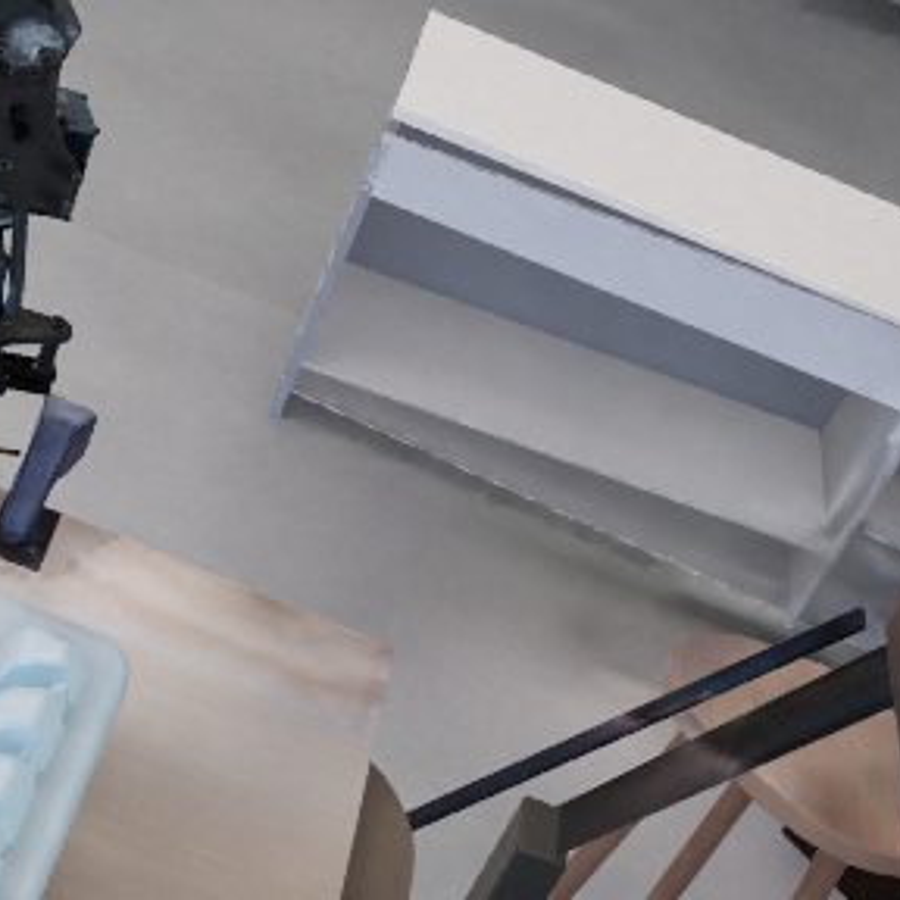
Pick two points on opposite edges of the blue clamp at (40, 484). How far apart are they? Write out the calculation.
Actual size: about 7.3 cm
Opposite edges: (10, 561), (73, 403)
Size in the image = sqrt((73 - 10)^2 + (561 - 403)^2) = 170 px
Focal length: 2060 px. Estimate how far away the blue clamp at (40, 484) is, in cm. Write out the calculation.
Distance = focal length * actual size / size in the image = 2060 * 7.3 / 170 = 88.5 cm
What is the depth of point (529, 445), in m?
2.254
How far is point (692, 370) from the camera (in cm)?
245.3
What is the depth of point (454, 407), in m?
2.273
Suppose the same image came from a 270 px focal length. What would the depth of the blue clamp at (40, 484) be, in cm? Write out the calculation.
Distance = focal length * actual size / size in the image = 270 * 7.3 / 170 = 11.6 cm
